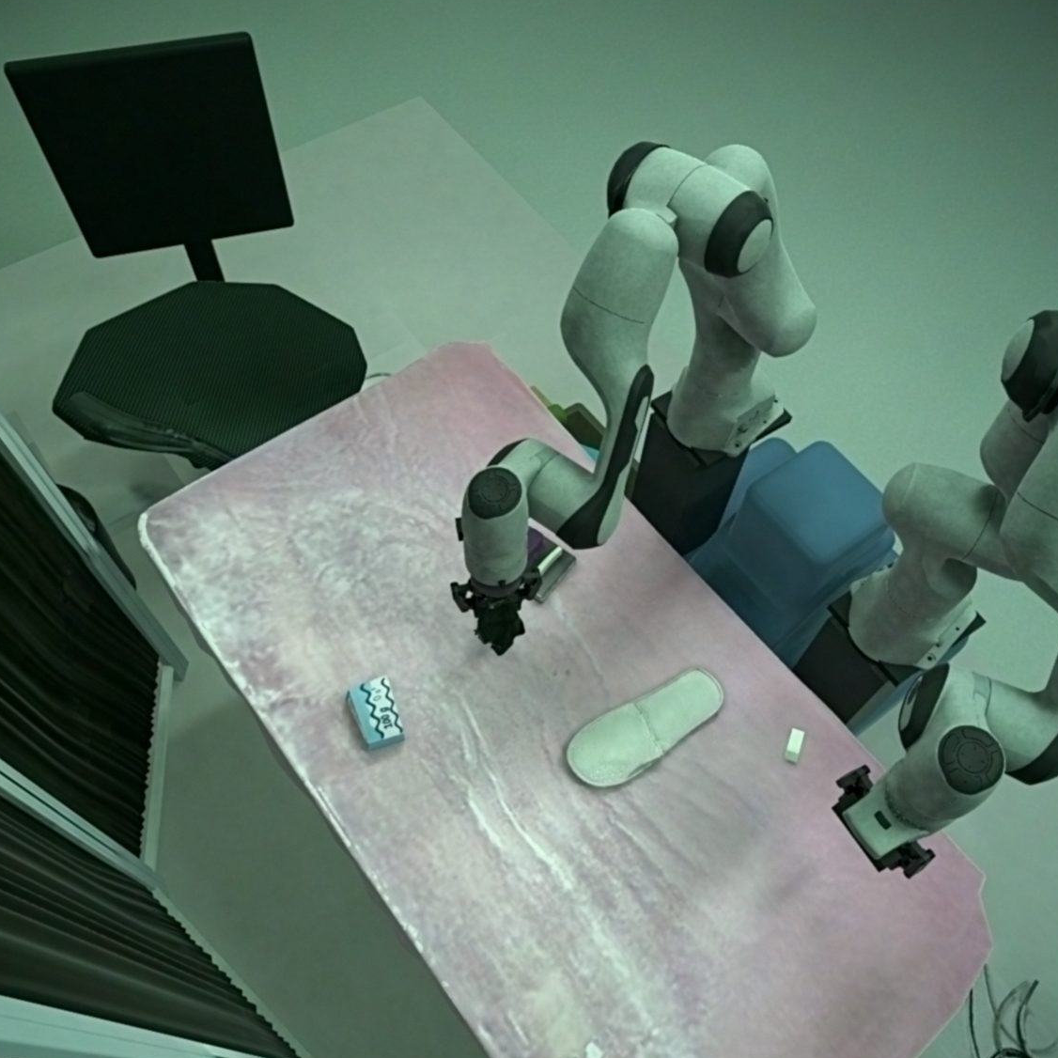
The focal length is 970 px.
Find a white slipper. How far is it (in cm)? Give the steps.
Location: (642, 735)
Edge pixels: (575, 774), (716, 680)
Size in the image = √((716 - 575)² + (774 - 680)²) = 169 px
Physical size ≈ 27.4 cm
Depth = focal length · physical size / size in the image = 970 · 27.4 / 169 = 157.3 cm
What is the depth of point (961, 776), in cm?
100.4
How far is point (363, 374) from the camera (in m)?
2.15
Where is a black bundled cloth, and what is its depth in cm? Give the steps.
Location: (491, 623)
Edge pixels: (482, 641), (516, 607)
Size in the image = √((516 - 482)² + (641 - 607)²) = 48 px
Physical size ≈ 7.4 cm
Depth = focal length · physical size / size in the image = 970 · 7.4 / 48 = 149.5 cm
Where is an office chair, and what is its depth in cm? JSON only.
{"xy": [185, 176], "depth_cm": 200.5}
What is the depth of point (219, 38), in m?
1.80
